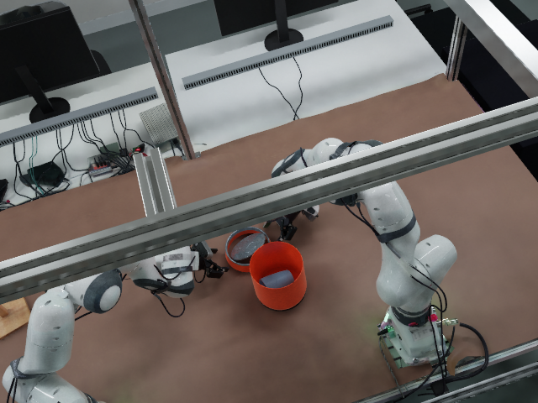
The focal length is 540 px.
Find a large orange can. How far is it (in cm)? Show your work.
Position in the image: (287, 296)
Edges: (271, 241), (285, 310)
Span in the image = √((285 - 271)² + (310 - 241)²) = 70 px
Physical span ≈ 23.9 cm
Depth = focal length · physical span / span in the image = 540 · 23.9 / 70 = 184.4 cm
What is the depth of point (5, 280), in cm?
69.3
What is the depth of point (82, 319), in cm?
195.4
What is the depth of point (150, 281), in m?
1.54
